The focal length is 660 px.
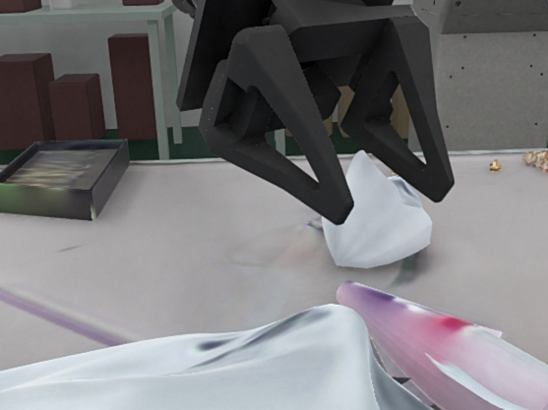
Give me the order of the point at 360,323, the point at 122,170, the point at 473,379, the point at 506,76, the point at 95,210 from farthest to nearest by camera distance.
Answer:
1. the point at 506,76
2. the point at 122,170
3. the point at 95,210
4. the point at 473,379
5. the point at 360,323

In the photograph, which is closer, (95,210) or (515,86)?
(95,210)

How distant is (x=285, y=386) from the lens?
15.9 centimetres

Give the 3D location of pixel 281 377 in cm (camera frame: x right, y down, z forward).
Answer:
(0.2, 4.4, 16.7)

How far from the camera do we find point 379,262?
398mm

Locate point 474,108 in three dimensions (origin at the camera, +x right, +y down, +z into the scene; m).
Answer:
(0.304, -0.146, 0.994)

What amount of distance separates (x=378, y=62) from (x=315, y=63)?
0.038 metres

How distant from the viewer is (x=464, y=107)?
993mm

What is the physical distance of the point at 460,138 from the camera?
3.315ft

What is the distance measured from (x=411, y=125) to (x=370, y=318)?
0.881m

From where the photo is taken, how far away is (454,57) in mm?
966

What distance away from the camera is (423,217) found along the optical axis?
38.7 cm

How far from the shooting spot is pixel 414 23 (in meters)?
0.292

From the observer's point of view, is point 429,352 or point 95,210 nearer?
point 429,352

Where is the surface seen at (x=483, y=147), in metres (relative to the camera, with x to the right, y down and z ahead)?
(0.325, -0.088, 1.017)

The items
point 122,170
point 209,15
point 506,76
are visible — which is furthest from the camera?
point 506,76

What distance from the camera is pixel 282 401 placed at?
0.493 feet

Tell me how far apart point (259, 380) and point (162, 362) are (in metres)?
0.060

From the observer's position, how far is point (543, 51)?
0.965 m

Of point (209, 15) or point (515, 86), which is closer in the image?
point (209, 15)

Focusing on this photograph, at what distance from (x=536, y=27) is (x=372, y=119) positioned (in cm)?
73.9

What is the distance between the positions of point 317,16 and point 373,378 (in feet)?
0.497

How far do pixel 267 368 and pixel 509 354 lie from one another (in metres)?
0.118
